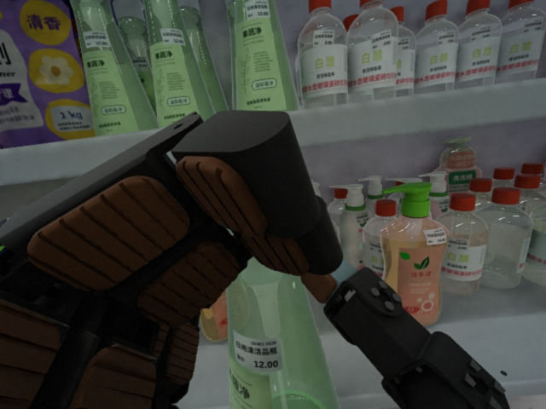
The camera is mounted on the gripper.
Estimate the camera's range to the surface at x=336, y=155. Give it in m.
The depth is 0.502 m.

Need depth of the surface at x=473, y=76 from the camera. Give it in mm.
Roughly 392 mm.

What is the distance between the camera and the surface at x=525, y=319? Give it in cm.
That's 31.1 cm.

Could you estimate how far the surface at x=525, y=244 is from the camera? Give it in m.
Maybe 0.337 m.

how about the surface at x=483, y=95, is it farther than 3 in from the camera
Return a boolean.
true

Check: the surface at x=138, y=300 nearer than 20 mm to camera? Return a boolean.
false

